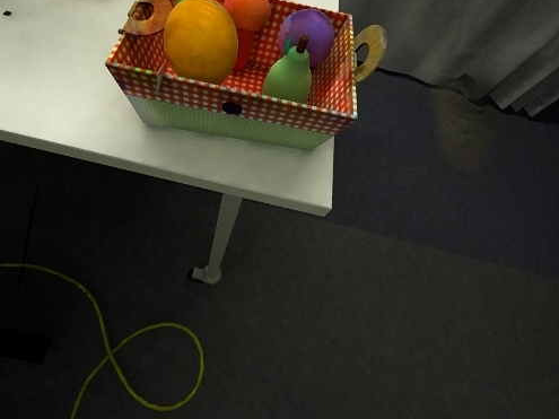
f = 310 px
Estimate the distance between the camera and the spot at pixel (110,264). I'd estimate 1006 millimetres.
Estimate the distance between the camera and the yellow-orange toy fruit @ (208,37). I'd estimate 279 millimetres.
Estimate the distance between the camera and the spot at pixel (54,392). I'd estimate 861 millimetres.
